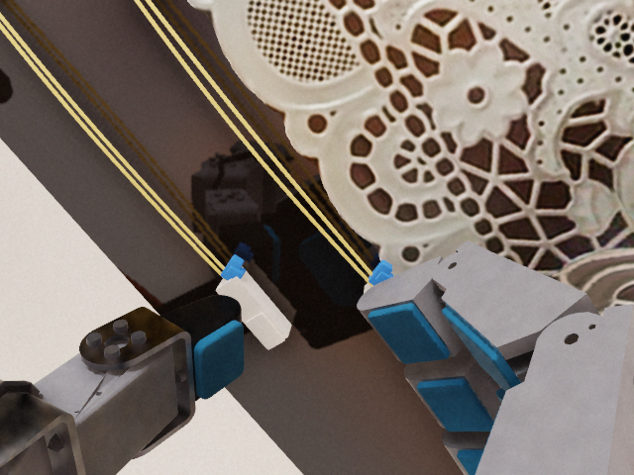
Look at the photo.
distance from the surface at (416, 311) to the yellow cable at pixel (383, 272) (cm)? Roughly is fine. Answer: Roughly 3 cm.
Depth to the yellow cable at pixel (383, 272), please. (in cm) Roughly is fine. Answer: Roughly 18 cm.
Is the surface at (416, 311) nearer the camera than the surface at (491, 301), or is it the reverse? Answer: The surface at (491, 301).
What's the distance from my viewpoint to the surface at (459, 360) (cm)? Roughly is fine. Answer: Roughly 18 cm.
